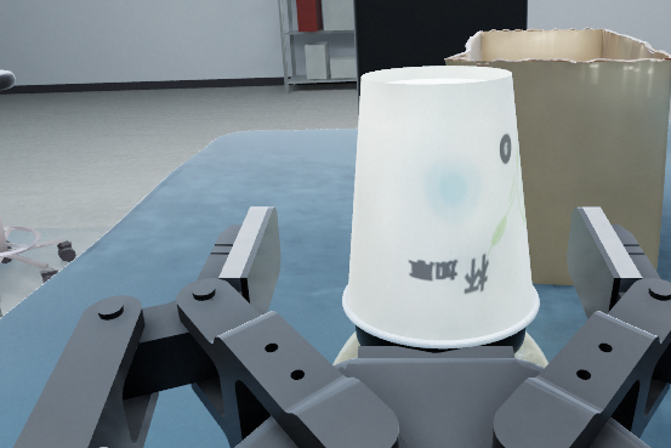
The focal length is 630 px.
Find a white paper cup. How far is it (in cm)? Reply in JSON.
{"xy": [459, 135], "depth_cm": 19.8}
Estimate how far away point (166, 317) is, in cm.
14.0
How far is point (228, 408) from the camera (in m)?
0.127
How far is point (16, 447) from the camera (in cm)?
10.2
